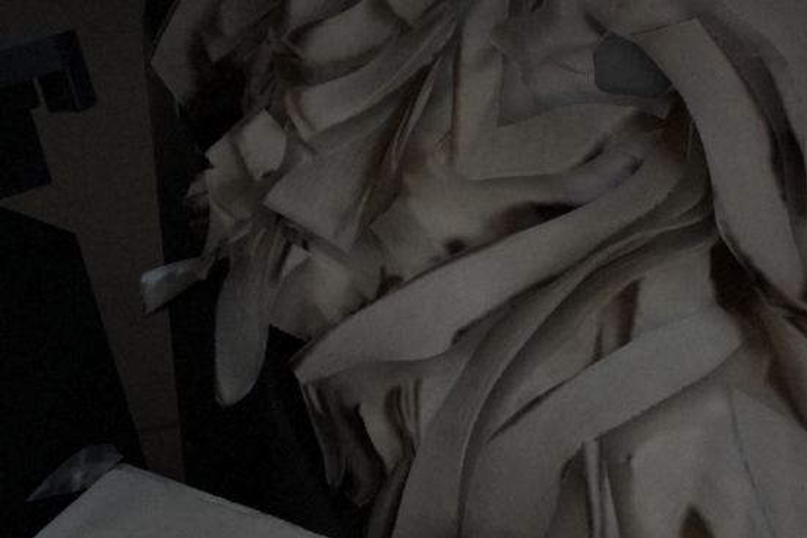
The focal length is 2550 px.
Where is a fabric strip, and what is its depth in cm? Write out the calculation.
Position in the image: (737, 161)
Edge pixels: (675, 23), (805, 310)
Size in the image = sqrt((805 - 675)^2 + (310 - 23)^2) = 315 px
Physical size ≈ 11.7 cm
Depth = focal length * physical size / size in the image = 2550 * 11.7 / 315 = 94.7 cm
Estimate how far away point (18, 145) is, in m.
0.469
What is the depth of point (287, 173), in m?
0.983
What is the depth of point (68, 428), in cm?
151.1
